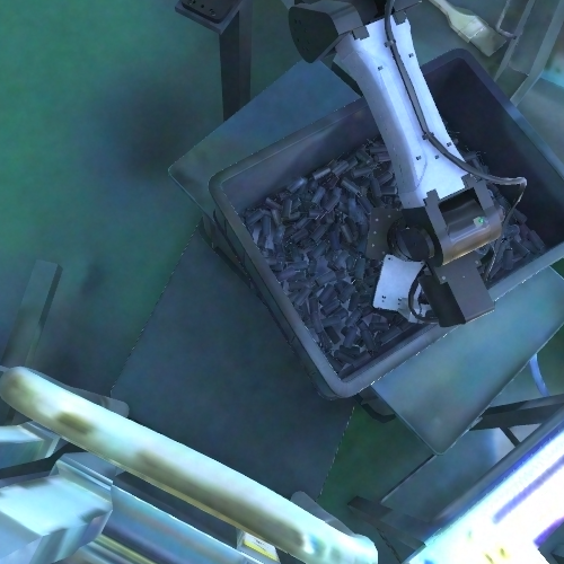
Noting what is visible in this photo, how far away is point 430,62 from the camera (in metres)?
0.832

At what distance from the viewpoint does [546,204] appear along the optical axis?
0.860m

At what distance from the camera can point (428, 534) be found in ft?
2.523

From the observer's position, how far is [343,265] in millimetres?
894

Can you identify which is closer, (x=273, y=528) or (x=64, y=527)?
(x=64, y=527)

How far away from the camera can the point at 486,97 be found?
2.756 ft

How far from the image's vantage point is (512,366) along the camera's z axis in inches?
34.96

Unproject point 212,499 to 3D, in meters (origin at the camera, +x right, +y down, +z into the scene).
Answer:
(-0.056, 0.168, 0.509)

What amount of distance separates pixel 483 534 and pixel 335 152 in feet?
1.704

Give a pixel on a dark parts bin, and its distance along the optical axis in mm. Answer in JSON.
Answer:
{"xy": [319, 139], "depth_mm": 825}

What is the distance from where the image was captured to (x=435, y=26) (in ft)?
3.315

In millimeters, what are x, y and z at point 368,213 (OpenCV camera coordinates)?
(121, -100, 892)

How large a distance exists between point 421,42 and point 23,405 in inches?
32.25

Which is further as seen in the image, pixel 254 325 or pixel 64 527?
pixel 254 325

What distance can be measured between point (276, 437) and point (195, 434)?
150 millimetres

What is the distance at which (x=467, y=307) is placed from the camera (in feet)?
2.175

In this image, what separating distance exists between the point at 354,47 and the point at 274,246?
363 mm

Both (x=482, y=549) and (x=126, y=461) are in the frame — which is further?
(x=482, y=549)
